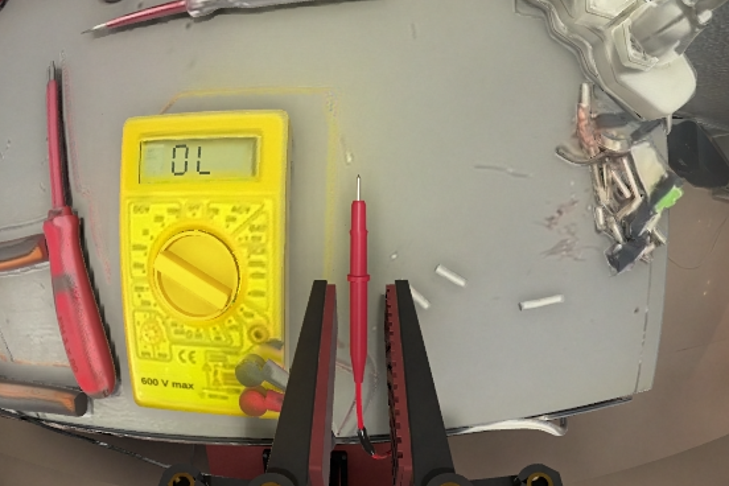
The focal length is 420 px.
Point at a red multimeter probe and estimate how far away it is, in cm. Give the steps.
Position in the image: (358, 285)
Edges: (358, 174), (358, 382)
Span in pixels = 382 - 174 = 208 px
Real span ≈ 9.1 cm
Depth = focal length · real span / span in pixels = 420 · 9.1 / 208 = 18.4 cm
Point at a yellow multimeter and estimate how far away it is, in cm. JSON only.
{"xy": [231, 260], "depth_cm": 15.5}
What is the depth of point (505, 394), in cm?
19.1
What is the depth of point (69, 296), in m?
0.156
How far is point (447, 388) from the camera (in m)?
0.189
